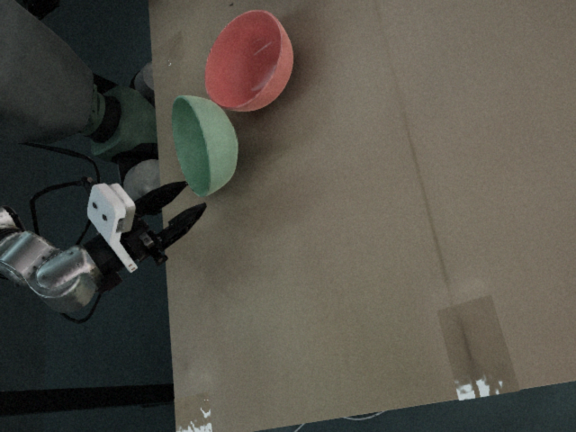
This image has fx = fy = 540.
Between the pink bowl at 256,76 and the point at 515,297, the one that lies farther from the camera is the pink bowl at 256,76.
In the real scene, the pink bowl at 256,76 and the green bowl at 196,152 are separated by 0.136 m, point to point.
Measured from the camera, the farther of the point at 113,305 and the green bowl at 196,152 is the point at 113,305.
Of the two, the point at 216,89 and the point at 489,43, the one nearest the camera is the point at 489,43.
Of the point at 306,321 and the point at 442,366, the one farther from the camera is the point at 306,321.
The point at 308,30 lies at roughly 0.712 m from the camera.
